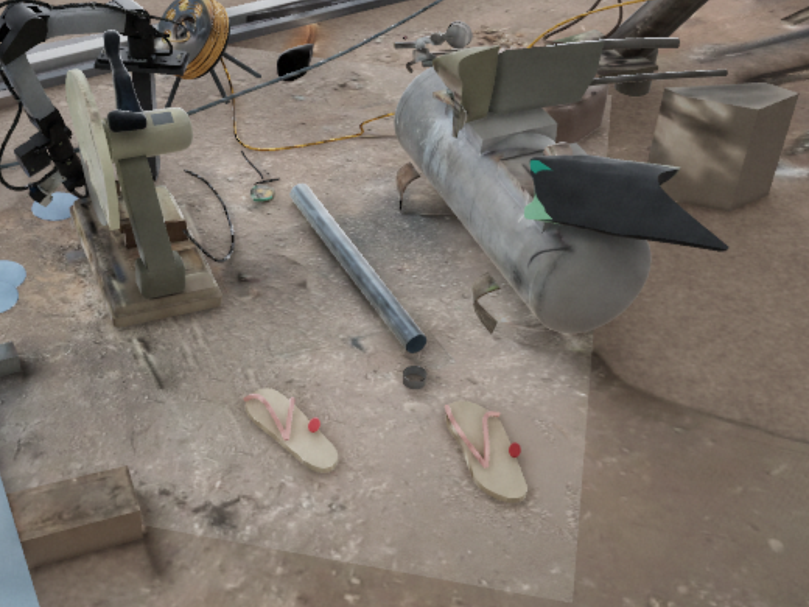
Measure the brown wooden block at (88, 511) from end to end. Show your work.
Real size ≈ 21.6 cm
Endpoints: (17, 531), (136, 499)
Size in the image = √((136 - 17)² + (531 - 499)²) = 123 px
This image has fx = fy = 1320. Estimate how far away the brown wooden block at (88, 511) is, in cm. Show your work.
Depth = focal length · real size / size in the image = 1320 · 21.6 / 123 = 231.8 cm
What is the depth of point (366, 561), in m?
2.38
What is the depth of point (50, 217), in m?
3.15
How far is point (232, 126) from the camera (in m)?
3.48
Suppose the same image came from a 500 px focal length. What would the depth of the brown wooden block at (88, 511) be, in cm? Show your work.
Depth = focal length · real size / size in the image = 500 · 21.6 / 123 = 87.8 cm
